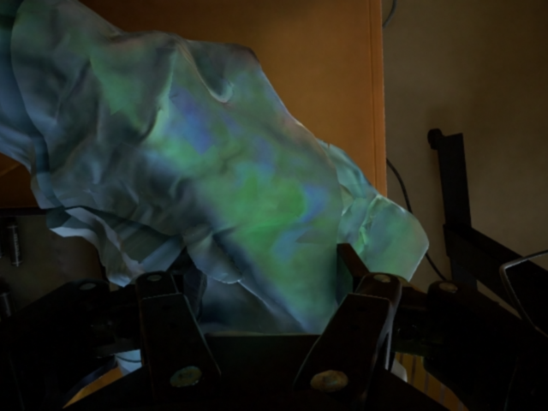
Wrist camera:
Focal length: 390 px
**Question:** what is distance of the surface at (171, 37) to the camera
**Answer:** roughly 0.182m

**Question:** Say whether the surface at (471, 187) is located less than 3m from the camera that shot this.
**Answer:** yes

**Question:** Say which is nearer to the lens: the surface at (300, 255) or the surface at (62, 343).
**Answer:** the surface at (62, 343)

